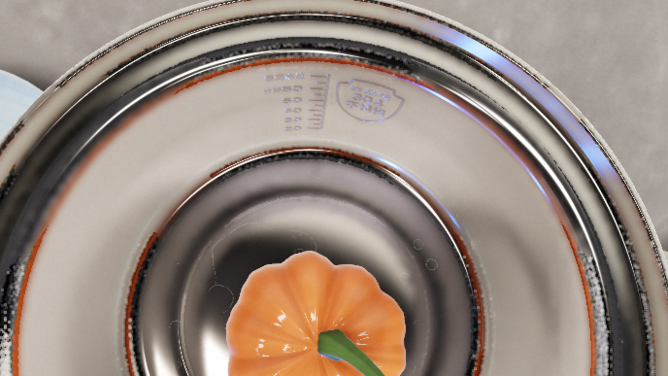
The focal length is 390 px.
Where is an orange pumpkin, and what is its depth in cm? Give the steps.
Location: (306, 373)
Edges: (228, 320), (399, 374)
Size in the image = sqrt((399 - 228)**2 + (374 - 320)**2) = 179 px
Actual size ~ 7.2 cm
Depth = focal length * actual size / size in the image = 390 * 7.2 / 179 = 15.7 cm
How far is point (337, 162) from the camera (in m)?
0.224
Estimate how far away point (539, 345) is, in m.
0.166
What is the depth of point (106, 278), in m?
0.187
